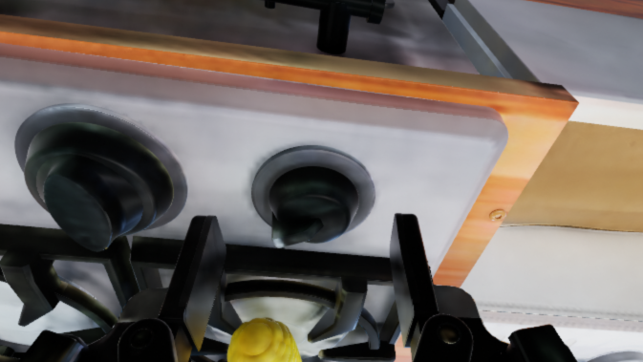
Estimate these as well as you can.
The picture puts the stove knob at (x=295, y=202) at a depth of 5.2 inches.
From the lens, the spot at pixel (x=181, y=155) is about 5.4 inches away.
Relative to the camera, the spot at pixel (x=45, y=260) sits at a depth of 6.4 inches.
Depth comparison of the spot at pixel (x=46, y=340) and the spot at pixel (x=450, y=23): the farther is the spot at pixel (x=450, y=23).
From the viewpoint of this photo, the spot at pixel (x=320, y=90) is 5.1 inches away.
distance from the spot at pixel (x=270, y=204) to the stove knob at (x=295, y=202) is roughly 0.6 inches
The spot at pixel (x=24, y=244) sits 6.3 inches from the camera.
